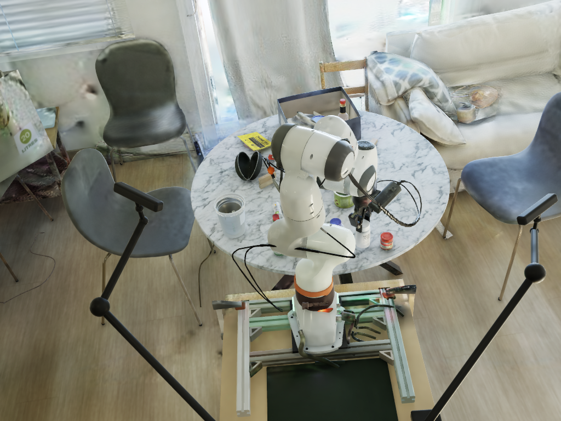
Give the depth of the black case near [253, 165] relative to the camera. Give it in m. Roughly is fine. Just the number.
2.7
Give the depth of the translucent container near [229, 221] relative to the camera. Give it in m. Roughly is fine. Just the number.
2.3
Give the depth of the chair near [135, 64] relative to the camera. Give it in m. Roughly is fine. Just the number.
3.6
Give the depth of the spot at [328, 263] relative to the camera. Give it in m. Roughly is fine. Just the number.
1.8
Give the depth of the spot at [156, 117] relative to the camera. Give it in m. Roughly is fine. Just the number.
3.6
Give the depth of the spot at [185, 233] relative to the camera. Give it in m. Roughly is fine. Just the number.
2.8
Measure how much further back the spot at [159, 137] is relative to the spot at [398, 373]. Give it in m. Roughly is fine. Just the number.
1.6
